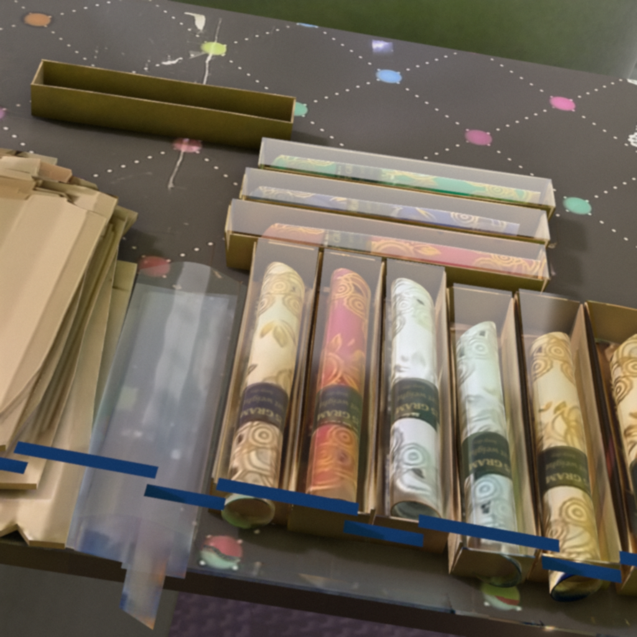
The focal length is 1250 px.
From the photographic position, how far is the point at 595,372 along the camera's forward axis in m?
0.493

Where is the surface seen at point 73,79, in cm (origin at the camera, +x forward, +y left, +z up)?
(61.0, 11.9, 11.6)

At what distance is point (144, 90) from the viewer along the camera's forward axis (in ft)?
2.008

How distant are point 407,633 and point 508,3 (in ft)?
1.319

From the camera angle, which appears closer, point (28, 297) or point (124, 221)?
point (28, 297)

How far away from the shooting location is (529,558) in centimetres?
41.4

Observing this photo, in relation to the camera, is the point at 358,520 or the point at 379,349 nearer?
the point at 358,520

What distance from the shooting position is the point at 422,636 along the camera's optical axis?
69.5 cm

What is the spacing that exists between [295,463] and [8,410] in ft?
0.325

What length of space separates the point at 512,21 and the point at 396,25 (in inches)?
3.02

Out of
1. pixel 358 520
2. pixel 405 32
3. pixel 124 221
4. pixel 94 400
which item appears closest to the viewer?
pixel 358 520

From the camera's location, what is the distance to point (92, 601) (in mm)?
683

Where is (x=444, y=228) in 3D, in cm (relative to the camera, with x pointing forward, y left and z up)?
(54.7, -5.5, 3.9)

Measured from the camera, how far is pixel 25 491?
41.5cm

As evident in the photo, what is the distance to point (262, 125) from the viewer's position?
0.595 m

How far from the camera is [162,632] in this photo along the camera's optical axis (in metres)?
0.674

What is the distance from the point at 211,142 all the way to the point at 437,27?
0.264 metres
